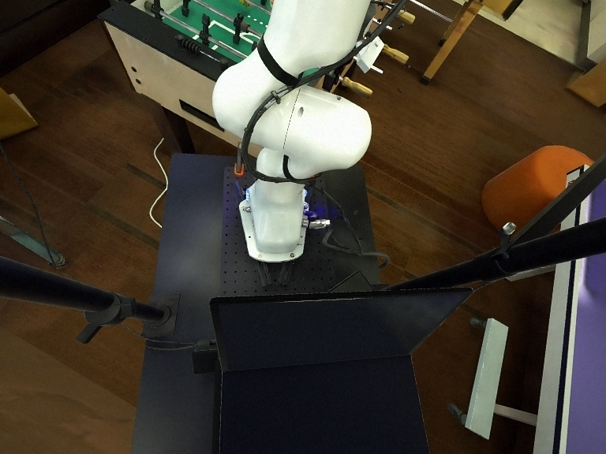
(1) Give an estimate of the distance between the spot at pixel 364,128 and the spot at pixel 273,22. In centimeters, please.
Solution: Looks like 17.9 cm.
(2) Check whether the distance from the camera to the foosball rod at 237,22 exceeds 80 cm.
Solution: Yep
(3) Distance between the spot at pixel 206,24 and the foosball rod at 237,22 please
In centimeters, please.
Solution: Just about 14.5 cm.
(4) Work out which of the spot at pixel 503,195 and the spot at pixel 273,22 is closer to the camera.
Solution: I'd say the spot at pixel 273,22.
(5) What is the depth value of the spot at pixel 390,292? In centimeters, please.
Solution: Looks like 37.3 cm.
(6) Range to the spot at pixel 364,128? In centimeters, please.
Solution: The spot at pixel 364,128 sits about 40.5 cm away.
